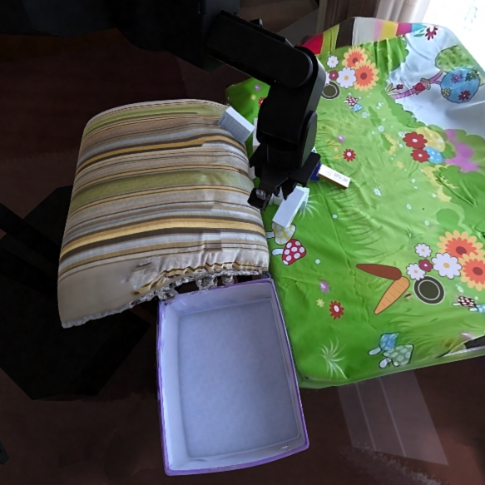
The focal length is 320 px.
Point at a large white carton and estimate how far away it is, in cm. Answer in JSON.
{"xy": [294, 200], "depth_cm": 67.8}
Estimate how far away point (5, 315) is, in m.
1.058
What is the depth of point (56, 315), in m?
1.047
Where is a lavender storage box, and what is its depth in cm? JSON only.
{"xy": [230, 399], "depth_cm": 70.4}
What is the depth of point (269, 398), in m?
0.700
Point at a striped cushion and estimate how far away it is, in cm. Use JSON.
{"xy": [175, 230], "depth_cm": 63.3}
